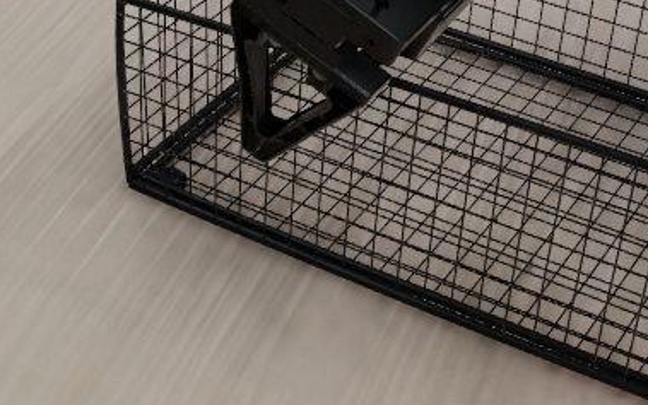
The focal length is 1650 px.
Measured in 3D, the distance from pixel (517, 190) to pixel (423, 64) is 11.3 cm.
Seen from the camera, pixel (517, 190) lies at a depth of 75.4 cm.
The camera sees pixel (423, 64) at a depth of 83.9 cm.
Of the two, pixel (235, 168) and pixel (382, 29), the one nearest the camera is pixel (382, 29).
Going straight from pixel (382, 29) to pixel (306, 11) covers 2.9 cm.
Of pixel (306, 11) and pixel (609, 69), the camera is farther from pixel (609, 69).
